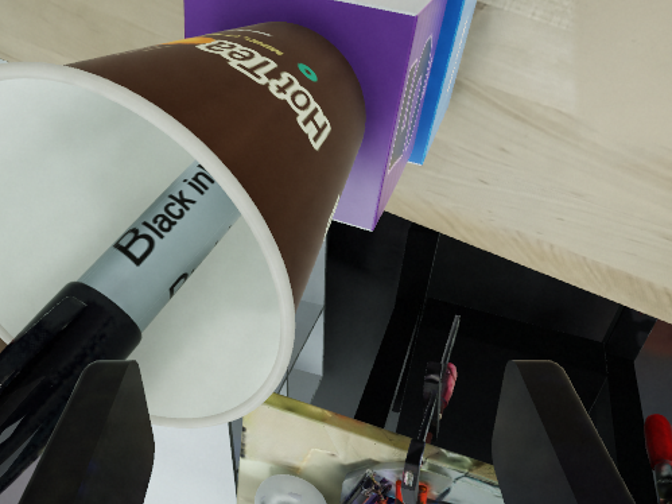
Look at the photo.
lens-to-point (371, 347) distance	1.689 m
point (496, 170) range from camera	0.371 m
depth reading for point (280, 179)	0.112 m
camera depth of point (142, 92)	0.097 m
spatial distance point (496, 170) to point (515, 227)	0.044 m
point (515, 227) depth estimate	0.388 m
